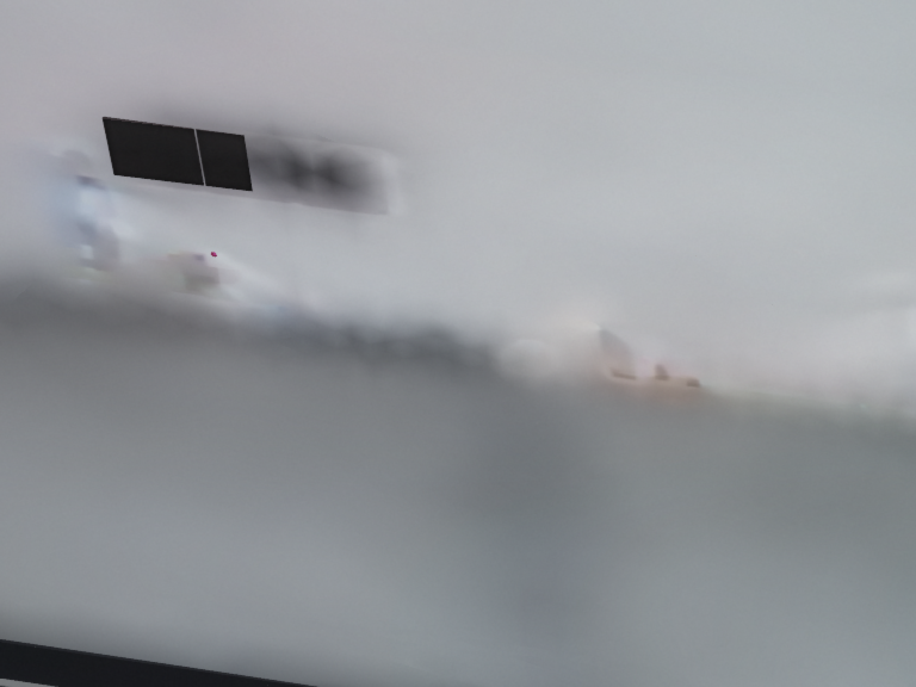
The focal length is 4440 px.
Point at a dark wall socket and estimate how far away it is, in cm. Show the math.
Pixel: (161, 150)
Edges: (107, 145), (199, 156)
Size in pixels = sqrt((199 - 107)^2 + (156 - 145)^2) = 93 px
Real size: about 8.7 cm
Distance = focal length * real size / size in pixels = 4440 * 8.7 / 93 = 415.4 cm
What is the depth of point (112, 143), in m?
4.073
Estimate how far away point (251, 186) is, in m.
4.087
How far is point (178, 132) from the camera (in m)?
4.042
